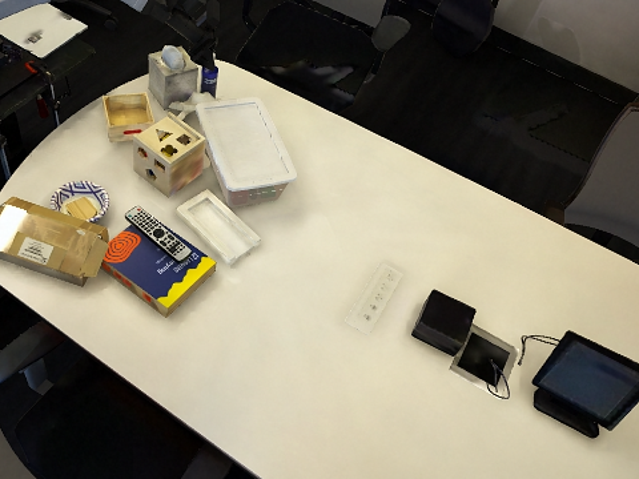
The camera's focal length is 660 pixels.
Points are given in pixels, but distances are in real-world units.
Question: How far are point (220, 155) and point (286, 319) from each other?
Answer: 49 cm

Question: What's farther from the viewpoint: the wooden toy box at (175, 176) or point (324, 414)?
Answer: the wooden toy box at (175, 176)

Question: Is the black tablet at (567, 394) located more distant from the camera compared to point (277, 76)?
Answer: no

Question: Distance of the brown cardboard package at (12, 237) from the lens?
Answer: 158 cm

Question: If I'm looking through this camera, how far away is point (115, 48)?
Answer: 328 cm

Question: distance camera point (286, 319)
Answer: 167 cm

